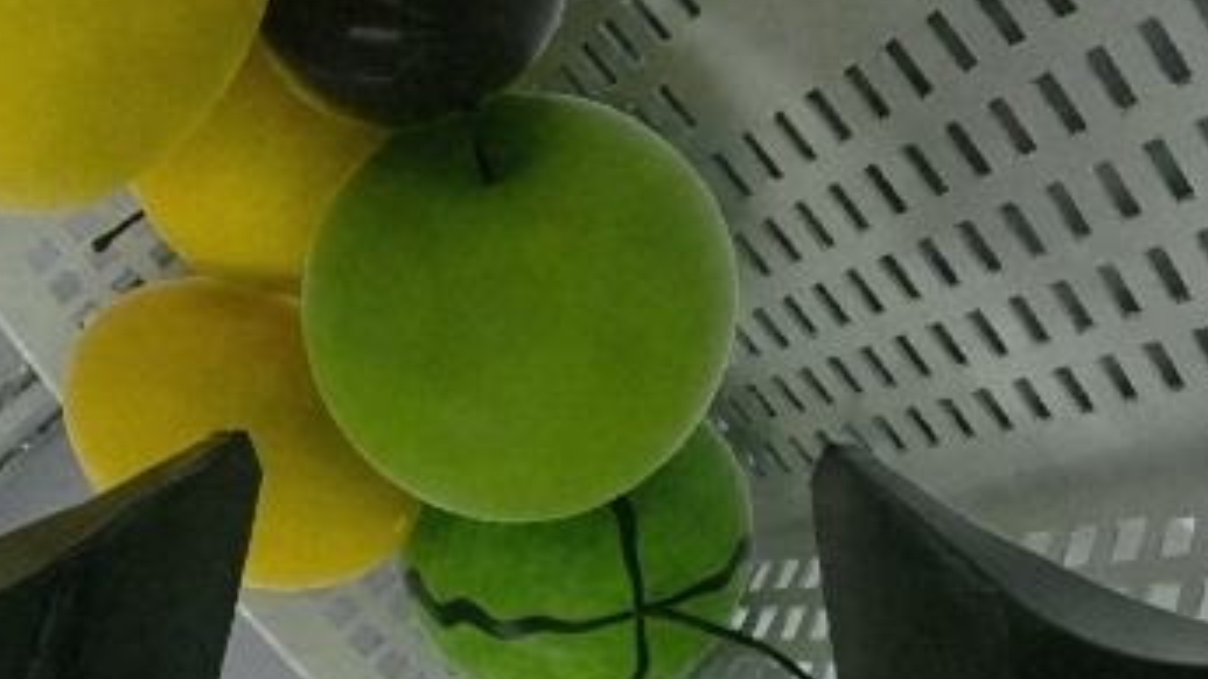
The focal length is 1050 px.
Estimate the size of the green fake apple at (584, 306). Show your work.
Actual size ≈ 7.3 cm
Opposite edges: (301, 306), (738, 306)
Size in pixels = 738 − 301 = 437 px
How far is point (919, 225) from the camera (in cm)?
17.0
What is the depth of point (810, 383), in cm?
21.7
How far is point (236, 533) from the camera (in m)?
0.141
